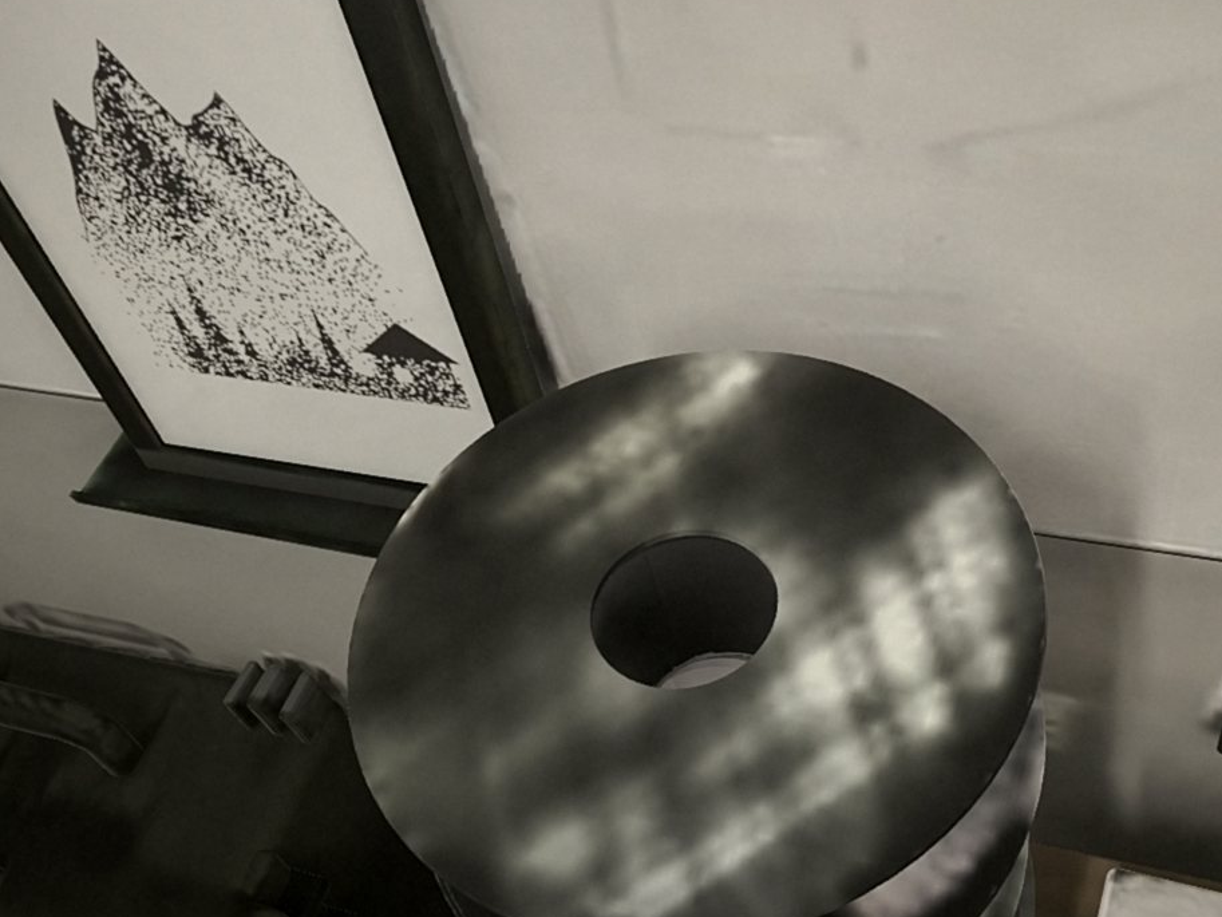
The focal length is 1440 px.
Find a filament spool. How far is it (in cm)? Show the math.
Location: (577, 807)
Edge pixels: (346, 688), (1042, 702)
Size in the image = sqrt((1042 - 346)^2 + (702 - 688)^2) = 696 px
Real size: about 19.1 cm
Depth = focal length * real size / size in the image = 1440 * 19.1 / 696 = 39.5 cm
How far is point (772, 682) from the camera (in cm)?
38.4
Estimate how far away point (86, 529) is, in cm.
101.1
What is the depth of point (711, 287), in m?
0.59
